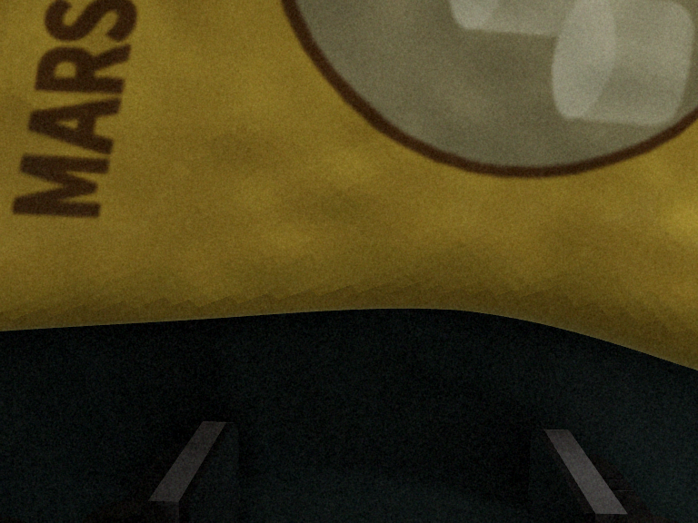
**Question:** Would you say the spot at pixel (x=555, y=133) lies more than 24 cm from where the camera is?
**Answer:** No.

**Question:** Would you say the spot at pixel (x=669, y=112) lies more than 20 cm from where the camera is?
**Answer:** No.

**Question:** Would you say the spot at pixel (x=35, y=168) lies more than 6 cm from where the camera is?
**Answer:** Yes.

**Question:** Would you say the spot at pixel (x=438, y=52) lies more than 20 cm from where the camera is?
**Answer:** No.

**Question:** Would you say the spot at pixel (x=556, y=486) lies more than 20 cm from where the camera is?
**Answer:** No.

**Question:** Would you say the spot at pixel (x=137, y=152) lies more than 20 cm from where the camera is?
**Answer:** No.

